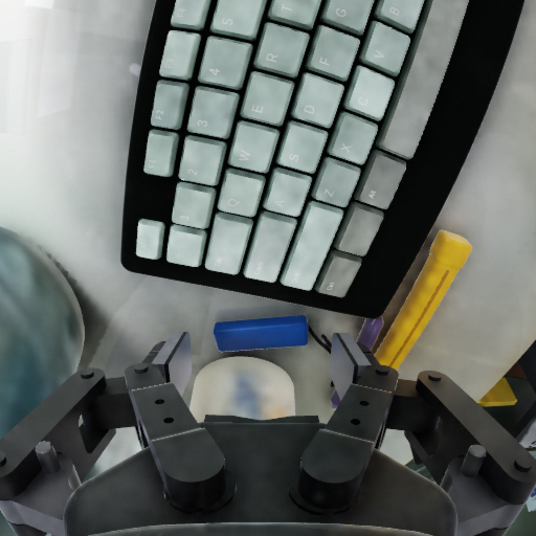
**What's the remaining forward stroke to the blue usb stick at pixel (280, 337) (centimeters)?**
1.8 cm

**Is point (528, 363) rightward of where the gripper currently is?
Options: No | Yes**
Yes

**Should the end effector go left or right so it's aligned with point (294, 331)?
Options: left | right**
right

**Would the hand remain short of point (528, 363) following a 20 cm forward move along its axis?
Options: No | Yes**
No

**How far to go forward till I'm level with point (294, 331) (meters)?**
0.016 m

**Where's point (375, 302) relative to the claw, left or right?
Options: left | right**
right

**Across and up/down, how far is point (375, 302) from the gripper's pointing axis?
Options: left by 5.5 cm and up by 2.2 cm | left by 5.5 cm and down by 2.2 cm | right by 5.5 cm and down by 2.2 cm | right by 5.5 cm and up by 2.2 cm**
right by 5.5 cm and up by 2.2 cm

